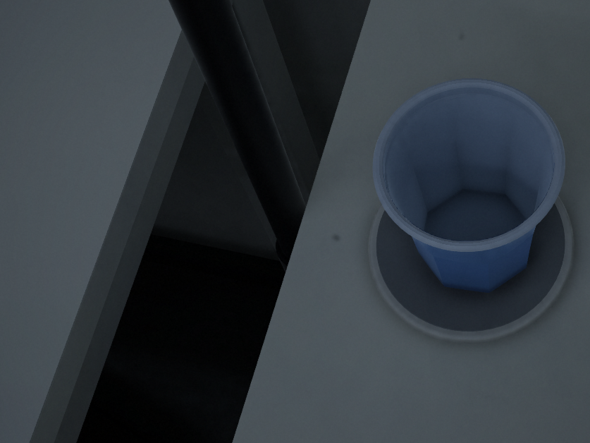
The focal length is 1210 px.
Any idea how wide the blue cup is? Answer in a sentence.

I'd say 7.0 centimetres.

What distance is the blue cup from the camera at? Answer in a sentence.

It's about 52.9 centimetres away.

